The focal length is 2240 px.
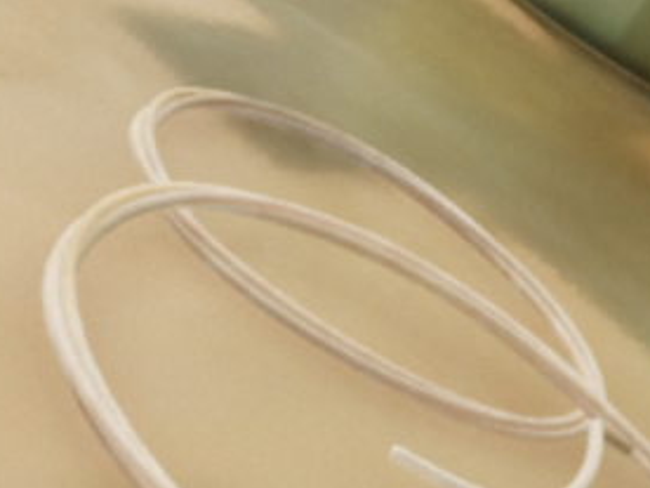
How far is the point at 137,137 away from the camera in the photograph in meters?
0.22

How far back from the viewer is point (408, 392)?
0.21 m

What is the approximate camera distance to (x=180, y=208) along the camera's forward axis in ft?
0.68

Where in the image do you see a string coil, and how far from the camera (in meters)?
(528,281), 0.252 meters

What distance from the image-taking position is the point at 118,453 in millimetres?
163

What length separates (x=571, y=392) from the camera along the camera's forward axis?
221mm

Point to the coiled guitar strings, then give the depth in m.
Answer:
(121,434), 0.163 m

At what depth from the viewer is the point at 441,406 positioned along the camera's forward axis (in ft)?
0.68

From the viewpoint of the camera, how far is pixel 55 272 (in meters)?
0.18

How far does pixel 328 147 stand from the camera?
26.0 cm
